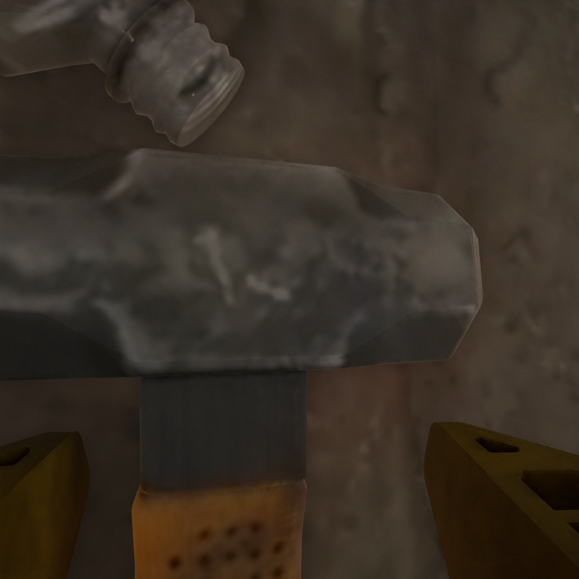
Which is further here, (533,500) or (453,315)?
(453,315)

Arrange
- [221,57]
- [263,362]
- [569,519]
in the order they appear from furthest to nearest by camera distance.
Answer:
[221,57]
[263,362]
[569,519]

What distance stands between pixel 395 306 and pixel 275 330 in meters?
0.024

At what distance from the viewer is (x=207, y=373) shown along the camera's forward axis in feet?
0.276

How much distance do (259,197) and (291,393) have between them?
3.6cm

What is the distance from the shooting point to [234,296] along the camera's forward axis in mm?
85

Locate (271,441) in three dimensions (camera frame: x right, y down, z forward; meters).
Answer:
(-0.003, 0.027, 0.089)

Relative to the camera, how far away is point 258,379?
9.0 centimetres

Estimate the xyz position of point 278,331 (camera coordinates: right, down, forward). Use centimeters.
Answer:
(-0.2, 0.7, 8.6)

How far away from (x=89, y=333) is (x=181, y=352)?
0.047 ft

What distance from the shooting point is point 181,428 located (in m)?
0.086

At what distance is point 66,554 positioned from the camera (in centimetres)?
8.7

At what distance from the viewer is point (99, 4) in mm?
102

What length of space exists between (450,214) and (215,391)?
5.9cm

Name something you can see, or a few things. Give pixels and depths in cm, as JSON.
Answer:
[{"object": "orange handled hammer", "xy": [117, 292], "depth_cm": 7.9}]

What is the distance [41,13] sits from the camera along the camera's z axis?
99 mm

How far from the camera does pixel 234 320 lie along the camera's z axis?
0.084 m

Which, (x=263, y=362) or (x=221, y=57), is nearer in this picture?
(x=263, y=362)
